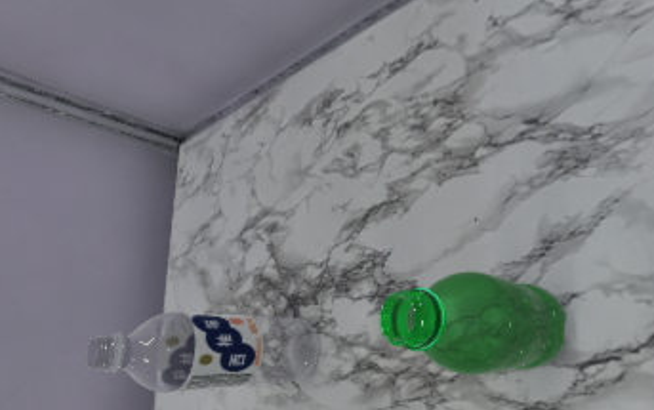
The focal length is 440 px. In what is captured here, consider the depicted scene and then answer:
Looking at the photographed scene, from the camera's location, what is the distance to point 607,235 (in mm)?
275

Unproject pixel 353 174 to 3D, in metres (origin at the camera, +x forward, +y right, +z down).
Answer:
(0.517, 0.038, -0.031)

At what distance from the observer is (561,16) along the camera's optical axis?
35.3 cm

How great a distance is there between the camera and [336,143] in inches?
21.87

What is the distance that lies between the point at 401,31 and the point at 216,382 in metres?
0.41

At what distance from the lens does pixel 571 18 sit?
1.133ft

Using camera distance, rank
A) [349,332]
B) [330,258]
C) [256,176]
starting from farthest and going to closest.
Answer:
1. [256,176]
2. [330,258]
3. [349,332]

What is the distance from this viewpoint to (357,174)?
0.51 m

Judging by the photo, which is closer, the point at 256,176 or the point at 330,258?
the point at 330,258

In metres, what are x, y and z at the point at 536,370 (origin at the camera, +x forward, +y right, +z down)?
(0.291, 0.157, 0.126)

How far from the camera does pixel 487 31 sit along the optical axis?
0.41 metres

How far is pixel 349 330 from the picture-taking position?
0.46 meters

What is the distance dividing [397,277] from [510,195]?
5.51 inches

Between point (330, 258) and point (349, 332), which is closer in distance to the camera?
point (349, 332)

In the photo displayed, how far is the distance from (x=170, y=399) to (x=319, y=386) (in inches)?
13.72

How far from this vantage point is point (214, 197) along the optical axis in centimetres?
76.7

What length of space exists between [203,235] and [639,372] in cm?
65.5
